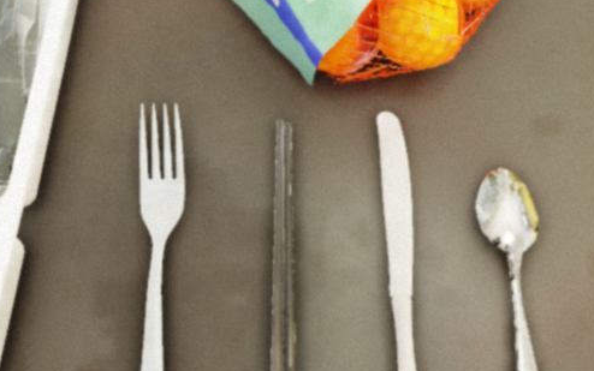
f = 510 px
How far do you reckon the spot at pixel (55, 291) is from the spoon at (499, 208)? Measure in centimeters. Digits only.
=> 24.6
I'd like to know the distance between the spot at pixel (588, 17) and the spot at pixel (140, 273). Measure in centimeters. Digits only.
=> 31.9
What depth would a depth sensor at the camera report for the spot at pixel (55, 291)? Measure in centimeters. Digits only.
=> 28.3
